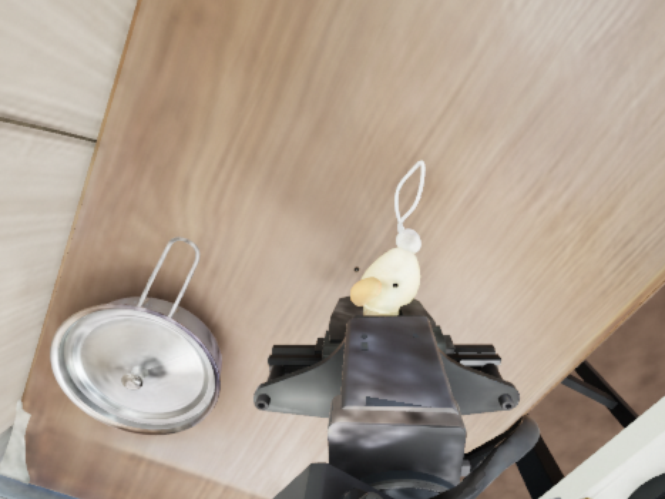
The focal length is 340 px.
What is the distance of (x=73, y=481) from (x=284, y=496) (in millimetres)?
360

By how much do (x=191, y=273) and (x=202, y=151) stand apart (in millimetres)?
70

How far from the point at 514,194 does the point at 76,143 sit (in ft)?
0.81

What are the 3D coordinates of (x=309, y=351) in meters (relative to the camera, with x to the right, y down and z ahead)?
(-0.009, 0.045, 0.150)

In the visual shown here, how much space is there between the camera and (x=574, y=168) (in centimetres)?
18.8

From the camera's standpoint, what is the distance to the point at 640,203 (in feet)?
0.63

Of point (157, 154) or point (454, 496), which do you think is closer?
point (454, 496)

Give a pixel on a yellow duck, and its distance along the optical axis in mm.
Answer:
(382,288), 162 mm

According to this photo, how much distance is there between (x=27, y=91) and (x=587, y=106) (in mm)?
267

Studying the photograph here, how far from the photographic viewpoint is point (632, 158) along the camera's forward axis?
0.18 metres

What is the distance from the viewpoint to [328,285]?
0.23 metres

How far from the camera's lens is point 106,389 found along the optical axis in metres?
0.25

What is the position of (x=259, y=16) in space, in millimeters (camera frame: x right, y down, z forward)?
(-35, -117, 179)

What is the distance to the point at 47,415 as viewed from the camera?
28.9cm

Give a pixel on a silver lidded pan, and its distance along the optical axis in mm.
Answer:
(126, 348), 232 mm

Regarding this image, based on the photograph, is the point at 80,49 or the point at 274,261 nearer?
the point at 80,49

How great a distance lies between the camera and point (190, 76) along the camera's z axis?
0.19 metres

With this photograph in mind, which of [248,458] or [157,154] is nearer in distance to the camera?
[157,154]

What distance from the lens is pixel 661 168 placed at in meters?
0.18
